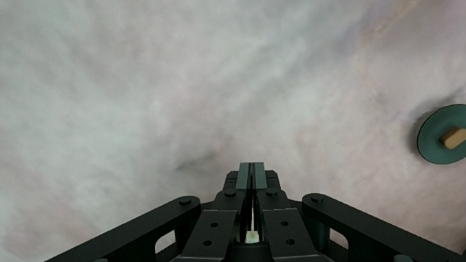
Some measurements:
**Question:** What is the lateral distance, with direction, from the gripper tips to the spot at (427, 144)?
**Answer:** 6.4 inches to the right

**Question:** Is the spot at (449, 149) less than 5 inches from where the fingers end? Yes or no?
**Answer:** no

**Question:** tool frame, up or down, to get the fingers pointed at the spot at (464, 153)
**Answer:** down

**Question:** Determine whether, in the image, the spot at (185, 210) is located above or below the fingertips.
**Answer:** below

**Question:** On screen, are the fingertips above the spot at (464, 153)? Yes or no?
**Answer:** no

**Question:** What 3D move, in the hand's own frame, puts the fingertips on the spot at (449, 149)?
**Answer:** 7.3 inches to the right / 0.6 inches down / 4.3 inches forward

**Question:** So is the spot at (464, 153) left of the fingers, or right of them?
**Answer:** right

